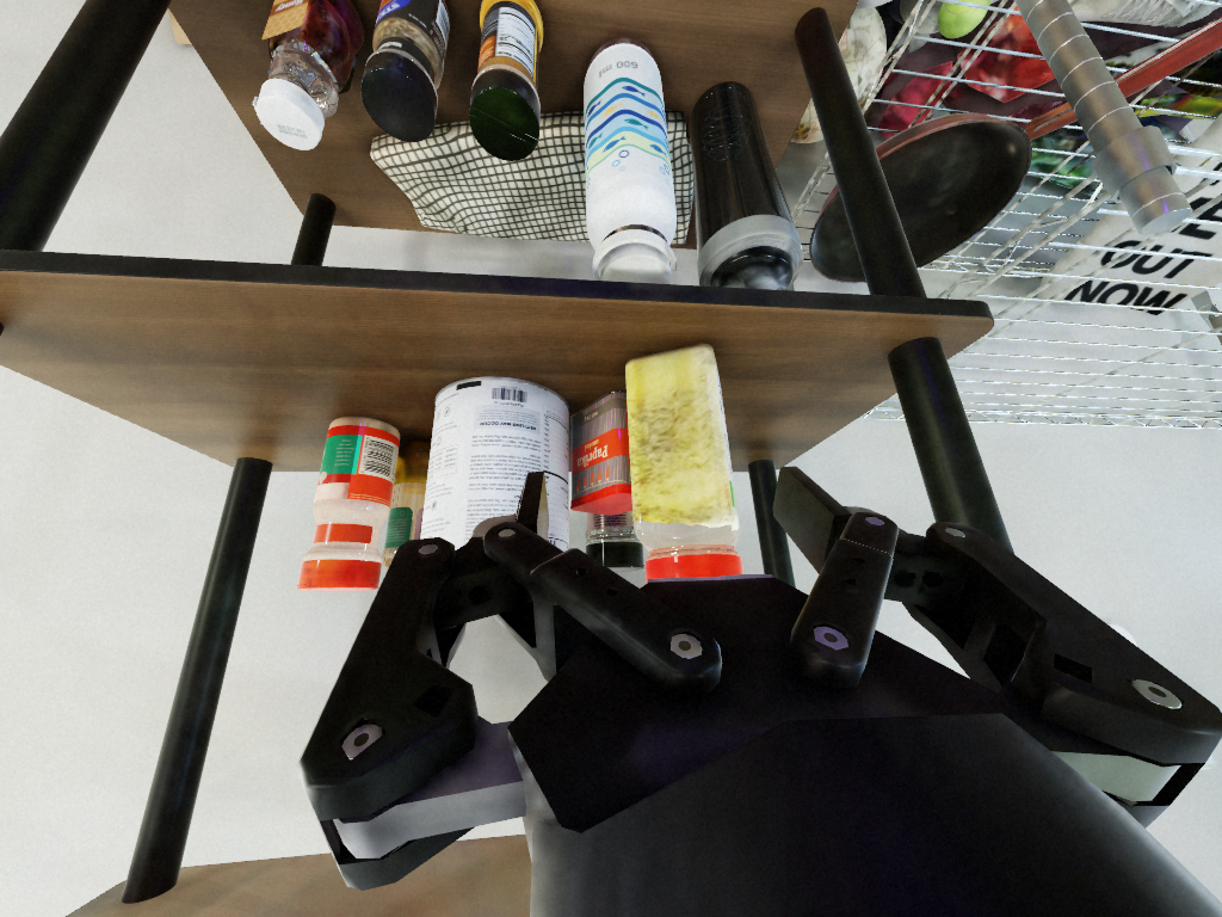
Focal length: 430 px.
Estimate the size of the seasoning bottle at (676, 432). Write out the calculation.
True size ≈ 12.3 cm
Edges: (668, 349), (689, 555)
Apparent size = sqrt((689 - 668)^2 + (555 - 349)^2) = 207 px
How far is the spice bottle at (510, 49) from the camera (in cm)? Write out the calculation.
True size ≈ 5.1 cm
Edges: (479, 47), (539, 51)
Apparent size = sqrt((539 - 479)^2 + (51 - 47)^2) = 60 px
Depth = focal length * true size / apparent size = 430 * 5.1 / 60 = 36.5 cm
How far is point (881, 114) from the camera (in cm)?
89.3
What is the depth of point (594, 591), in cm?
8.4
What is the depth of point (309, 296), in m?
0.21
